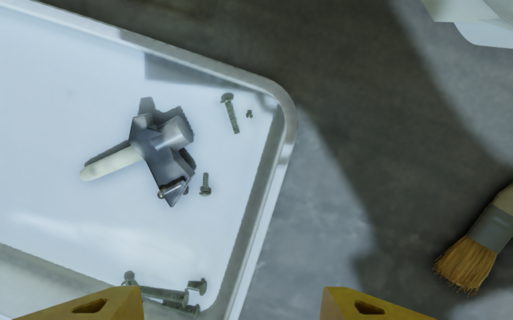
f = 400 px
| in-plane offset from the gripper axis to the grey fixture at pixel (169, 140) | Left by 3.6 cm, then down by 1.3 cm. |
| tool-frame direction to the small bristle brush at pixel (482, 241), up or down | Down. |
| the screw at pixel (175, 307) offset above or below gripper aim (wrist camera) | Down by 11.7 cm. |
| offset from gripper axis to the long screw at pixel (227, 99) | Left by 0.6 cm, then up by 0.6 cm. |
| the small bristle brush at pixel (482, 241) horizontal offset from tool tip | Right by 12.3 cm. |
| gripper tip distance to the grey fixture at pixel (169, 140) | 12.7 cm. |
